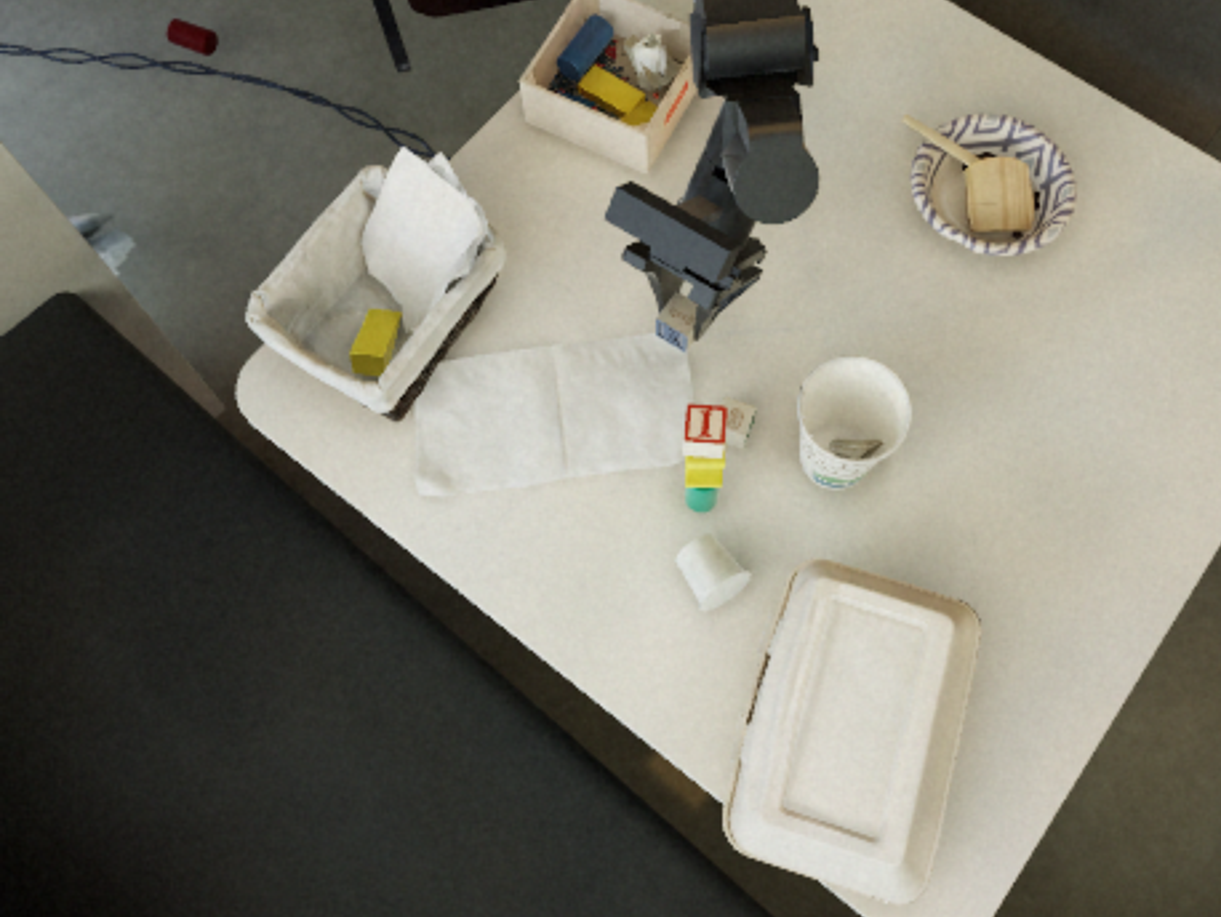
[request] Need the takeout clamshell box at pixel <809, 769>'s length. (in centimetres) Format: JSON
[reply] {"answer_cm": 22.5}
[request] What depth would a depth sensor at the camera report for the lined basket at pixel <318, 270> in centimetres? Format: JSON
[reply] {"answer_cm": 101.8}
[request] Depth-wise, the light wooden scoop at pixel <1009, 201> or the takeout clamshell box at pixel <809, 769>: which comes first? Format: JSON
[reply] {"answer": "takeout clamshell box"}
[request] Judging from the image, how far is the lined basket at pixel <318, 270> from the takeout clamshell box at pixel <809, 769> in centimetres? Format: JSON
[reply] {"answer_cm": 57.4}
